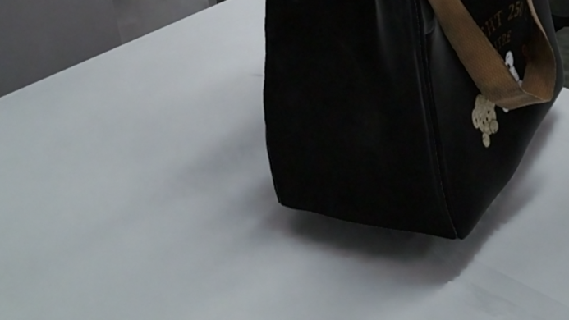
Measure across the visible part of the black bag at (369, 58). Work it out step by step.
Actual span ≈ 23.3 cm
Endpoints: (265, 56), (562, 62)
Apparent span = √((562 - 265)² + (62 - 56)²) = 297 px
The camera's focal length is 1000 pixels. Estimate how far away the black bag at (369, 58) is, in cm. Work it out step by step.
Depth = focal length · actual span / apparent span = 1000 · 23.3 / 297 = 78.5 cm
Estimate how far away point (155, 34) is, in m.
1.127
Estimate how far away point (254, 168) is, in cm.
86.1
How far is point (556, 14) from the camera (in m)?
1.053
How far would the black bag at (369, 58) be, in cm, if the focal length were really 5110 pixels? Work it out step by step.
Depth = focal length · actual span / apparent span = 5110 · 23.3 / 297 = 400.9 cm
